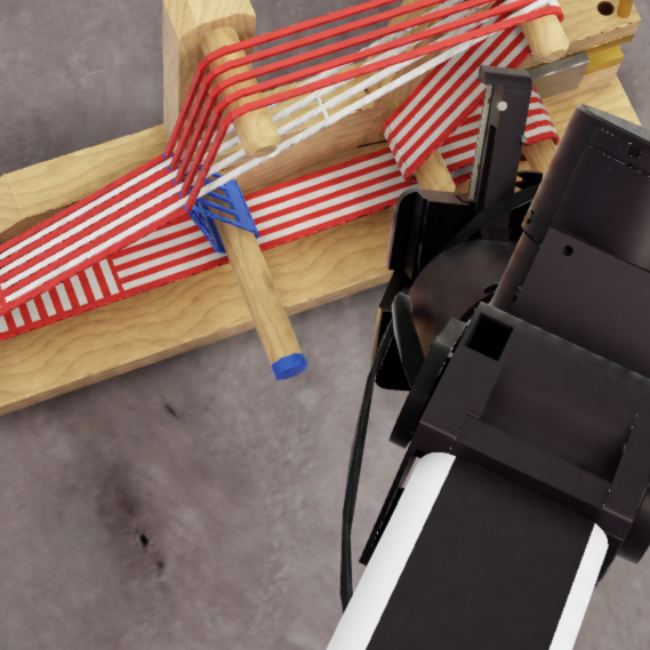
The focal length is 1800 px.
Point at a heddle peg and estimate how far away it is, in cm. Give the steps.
Location: (288, 367)
Opposite edges: (245, 300), (276, 288)
Size in the image = sqrt((276 - 245)^2 + (300 - 288)^2) = 33 px
Physical size: about 1.4 cm
Distance = focal length * physical size / size in the image = 1800 * 1.4 / 33 = 76.4 cm
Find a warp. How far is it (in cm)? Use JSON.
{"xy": [57, 281], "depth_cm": 72.4}
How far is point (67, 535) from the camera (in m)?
0.78
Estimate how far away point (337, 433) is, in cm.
80.3
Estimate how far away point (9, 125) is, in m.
0.84
